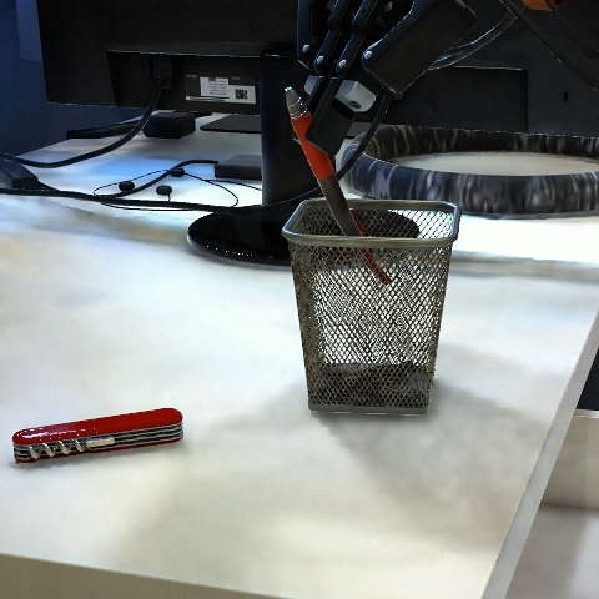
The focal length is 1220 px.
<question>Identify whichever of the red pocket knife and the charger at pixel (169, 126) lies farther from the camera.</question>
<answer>The charger.</answer>
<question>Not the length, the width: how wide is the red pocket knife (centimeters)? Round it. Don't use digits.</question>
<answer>Two centimetres.</answer>
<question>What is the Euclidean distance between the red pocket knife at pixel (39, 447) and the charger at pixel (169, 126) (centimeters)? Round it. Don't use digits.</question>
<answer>Ninety-eight centimetres.</answer>
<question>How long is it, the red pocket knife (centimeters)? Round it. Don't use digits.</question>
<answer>Nine centimetres.</answer>
